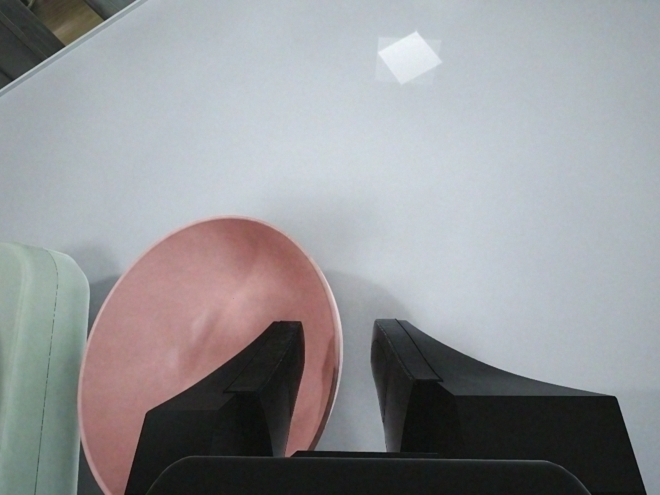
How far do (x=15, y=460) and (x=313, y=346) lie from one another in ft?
0.494

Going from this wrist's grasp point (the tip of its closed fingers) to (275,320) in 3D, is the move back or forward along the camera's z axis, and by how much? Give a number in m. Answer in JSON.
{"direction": "forward", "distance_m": 0.050}

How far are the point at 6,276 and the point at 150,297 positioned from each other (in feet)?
0.296

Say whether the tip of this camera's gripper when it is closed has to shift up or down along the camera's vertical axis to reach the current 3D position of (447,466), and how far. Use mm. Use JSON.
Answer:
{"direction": "up", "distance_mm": 22}

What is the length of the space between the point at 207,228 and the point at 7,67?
3.640 ft

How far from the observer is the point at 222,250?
16.6cm

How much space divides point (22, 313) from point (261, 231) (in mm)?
144

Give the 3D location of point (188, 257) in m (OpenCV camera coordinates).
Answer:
(-0.083, 0.006, 0.163)

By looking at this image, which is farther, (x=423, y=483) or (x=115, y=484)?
(x=115, y=484)

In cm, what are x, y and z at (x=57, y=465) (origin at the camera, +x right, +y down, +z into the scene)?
(-14.5, 11.6, 15.2)

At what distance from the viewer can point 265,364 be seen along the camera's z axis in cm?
8.3

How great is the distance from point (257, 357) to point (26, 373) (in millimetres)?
155

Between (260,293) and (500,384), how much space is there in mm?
146

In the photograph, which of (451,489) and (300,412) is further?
(300,412)

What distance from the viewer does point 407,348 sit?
0.076 meters

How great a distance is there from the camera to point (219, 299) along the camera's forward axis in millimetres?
180

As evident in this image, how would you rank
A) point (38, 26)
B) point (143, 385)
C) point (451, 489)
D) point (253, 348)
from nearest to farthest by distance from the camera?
point (451, 489) → point (253, 348) → point (143, 385) → point (38, 26)

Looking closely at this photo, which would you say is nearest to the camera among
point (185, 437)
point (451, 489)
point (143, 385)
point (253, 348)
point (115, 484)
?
point (451, 489)

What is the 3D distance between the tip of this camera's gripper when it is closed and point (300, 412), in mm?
51

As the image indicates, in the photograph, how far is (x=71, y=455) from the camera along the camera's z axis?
0.524ft

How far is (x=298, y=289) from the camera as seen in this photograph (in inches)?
6.45

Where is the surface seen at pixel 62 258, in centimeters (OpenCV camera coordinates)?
(-18.1, 0.8, 19.4)

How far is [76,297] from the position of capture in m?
0.187

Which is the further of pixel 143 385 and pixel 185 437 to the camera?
pixel 143 385

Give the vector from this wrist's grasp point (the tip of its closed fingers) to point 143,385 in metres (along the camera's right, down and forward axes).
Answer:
(-0.106, 0.035, 0.034)

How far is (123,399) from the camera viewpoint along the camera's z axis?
145mm

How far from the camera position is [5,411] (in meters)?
0.143
